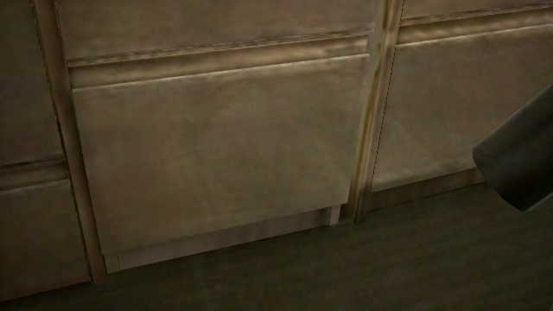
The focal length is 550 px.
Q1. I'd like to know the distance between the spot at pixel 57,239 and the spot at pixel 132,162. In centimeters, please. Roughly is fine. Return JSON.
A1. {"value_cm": 16}

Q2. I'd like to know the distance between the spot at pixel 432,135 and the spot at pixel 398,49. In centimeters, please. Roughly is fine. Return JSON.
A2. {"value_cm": 19}

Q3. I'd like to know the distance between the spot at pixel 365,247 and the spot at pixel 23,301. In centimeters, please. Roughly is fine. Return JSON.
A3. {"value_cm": 53}

